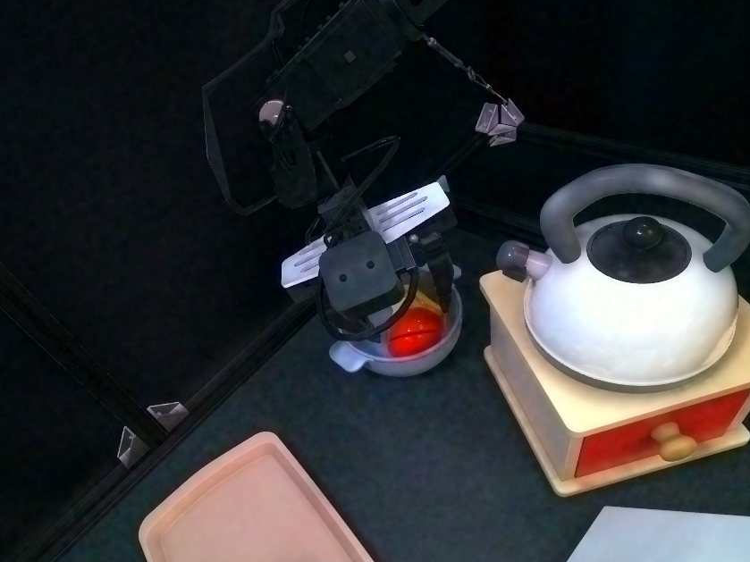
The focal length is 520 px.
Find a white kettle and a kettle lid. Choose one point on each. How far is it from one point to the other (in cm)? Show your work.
White kettle: pixel (624, 319), depth ≈ 30.1 cm
Kettle lid: pixel (645, 240), depth ≈ 29.9 cm
Gap across the image ≈ 4.7 cm
Depth gap = 30.1 - 29.9 = 0.2 cm
Total distance = √(gap across the image² + depth gap²) = √(4.7² + 0.2²) = 4.7 cm
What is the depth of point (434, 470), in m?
0.443
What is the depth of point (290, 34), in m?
0.447
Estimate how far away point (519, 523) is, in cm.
39.9
